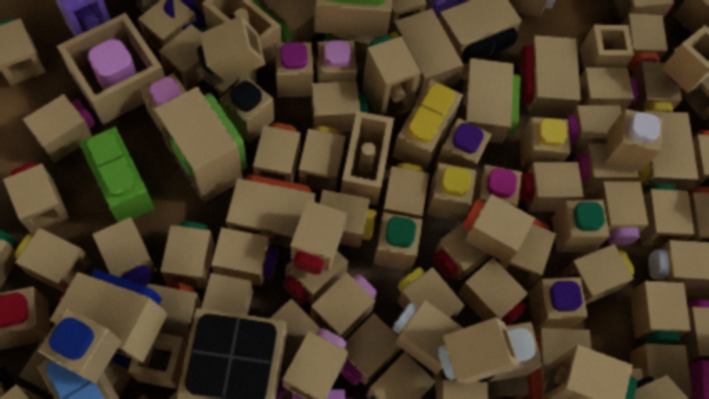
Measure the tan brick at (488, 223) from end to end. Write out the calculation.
True span ≈ 1.2 cm
Edge pixels: (468, 212), (523, 242)
Apparent span = √((523 − 468)² + (242 − 212)²) = 63 px
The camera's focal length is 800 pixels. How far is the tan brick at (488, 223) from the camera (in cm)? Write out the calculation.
Depth = focal length × true span ÷ apparent span = 800 × 1.2 ÷ 63 = 15.2 cm
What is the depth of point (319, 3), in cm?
16.5
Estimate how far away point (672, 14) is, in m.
0.193
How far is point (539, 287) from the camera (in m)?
0.154
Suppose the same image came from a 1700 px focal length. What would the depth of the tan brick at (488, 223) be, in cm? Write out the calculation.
Depth = focal length × true span ÷ apparent span = 1700 × 1.2 ÷ 63 = 32.4 cm
